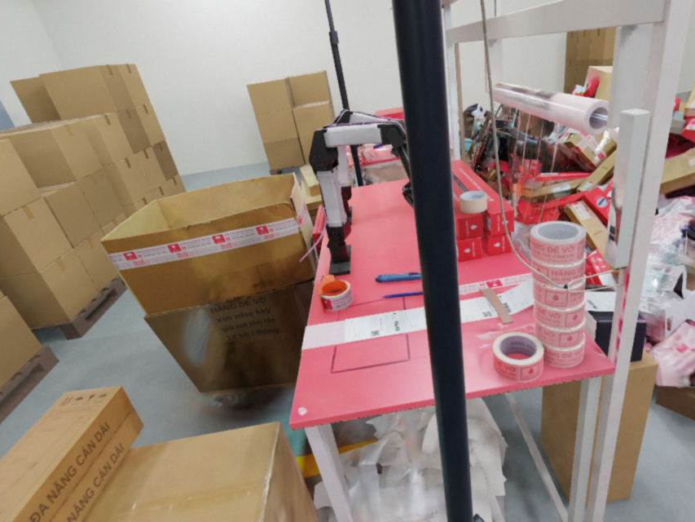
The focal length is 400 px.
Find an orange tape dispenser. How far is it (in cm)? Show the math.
Location: (339, 298)
Edges: (318, 295), (351, 288)
Span in the image = sqrt((351 - 318)^2 + (295 - 288)^2) = 34 px
Real span ≈ 9.7 cm
Depth = focal length * real span / span in the image = 400 * 9.7 / 34 = 114.1 cm
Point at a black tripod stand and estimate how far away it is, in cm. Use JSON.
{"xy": [435, 234], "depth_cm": 36.0}
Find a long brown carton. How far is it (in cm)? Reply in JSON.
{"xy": [24, 470], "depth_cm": 97.8}
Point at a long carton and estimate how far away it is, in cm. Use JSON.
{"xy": [68, 511], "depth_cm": 98.5}
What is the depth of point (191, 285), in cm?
175.5
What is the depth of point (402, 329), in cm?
107.4
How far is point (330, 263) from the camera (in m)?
1.440
